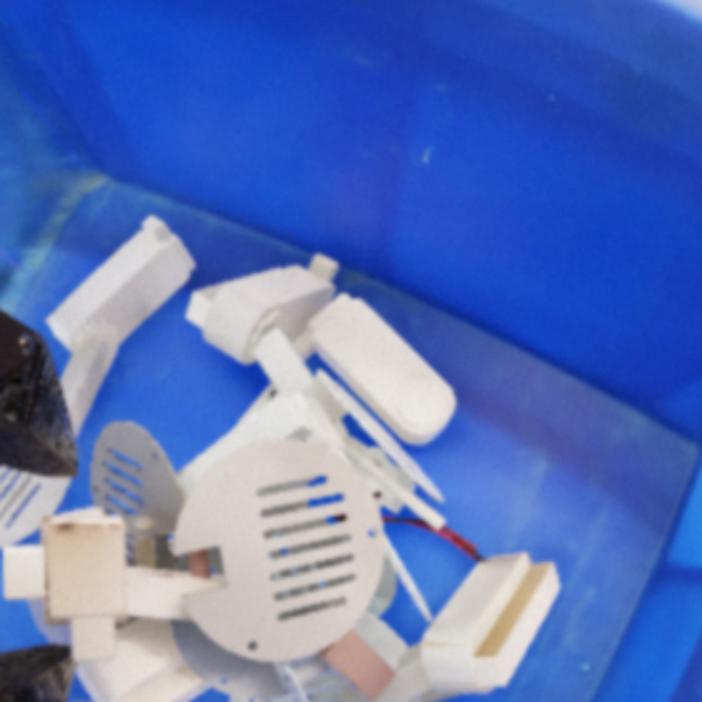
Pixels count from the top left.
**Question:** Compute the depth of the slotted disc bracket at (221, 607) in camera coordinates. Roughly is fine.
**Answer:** 20 cm

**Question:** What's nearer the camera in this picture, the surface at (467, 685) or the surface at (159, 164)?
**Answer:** The surface at (467, 685)

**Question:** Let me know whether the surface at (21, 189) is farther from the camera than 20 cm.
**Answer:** Yes

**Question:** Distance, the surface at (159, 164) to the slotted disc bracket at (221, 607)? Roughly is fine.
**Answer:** 22 cm

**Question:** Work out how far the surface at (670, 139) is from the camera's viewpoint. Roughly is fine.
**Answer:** 17 cm

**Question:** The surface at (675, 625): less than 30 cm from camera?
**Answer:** Yes

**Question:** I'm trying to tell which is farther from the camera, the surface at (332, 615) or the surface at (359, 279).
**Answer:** The surface at (359, 279)

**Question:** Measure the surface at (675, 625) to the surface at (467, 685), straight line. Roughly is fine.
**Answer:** 10 cm

